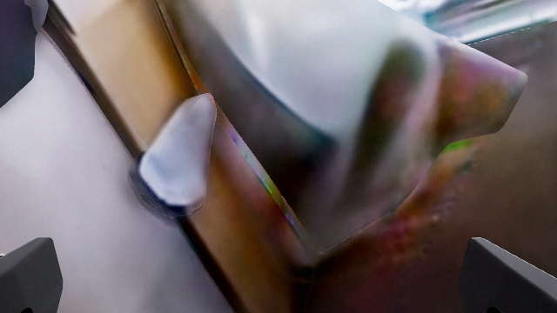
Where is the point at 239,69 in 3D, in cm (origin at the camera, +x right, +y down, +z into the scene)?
(-5.3, -11.9, 71.5)

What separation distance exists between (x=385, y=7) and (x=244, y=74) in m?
0.21

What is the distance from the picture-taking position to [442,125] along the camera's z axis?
29.35 inches

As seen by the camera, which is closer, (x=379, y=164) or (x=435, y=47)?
(x=435, y=47)

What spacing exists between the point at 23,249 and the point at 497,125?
0.73 m

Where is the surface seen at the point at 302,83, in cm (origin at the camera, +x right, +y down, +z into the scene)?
(3.4, -10.5, 74.0)

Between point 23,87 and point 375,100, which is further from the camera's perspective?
point 375,100

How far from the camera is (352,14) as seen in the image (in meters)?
0.68

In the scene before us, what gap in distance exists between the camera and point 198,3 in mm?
660

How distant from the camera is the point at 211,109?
0.75 metres

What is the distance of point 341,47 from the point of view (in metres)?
0.71

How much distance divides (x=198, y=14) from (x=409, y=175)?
39.6cm

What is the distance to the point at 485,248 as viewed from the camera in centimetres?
10.5

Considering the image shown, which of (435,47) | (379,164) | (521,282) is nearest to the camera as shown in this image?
(521,282)

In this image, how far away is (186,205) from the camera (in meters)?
0.70

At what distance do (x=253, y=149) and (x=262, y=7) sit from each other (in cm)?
21.4

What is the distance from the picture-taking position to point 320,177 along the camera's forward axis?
2.724 feet

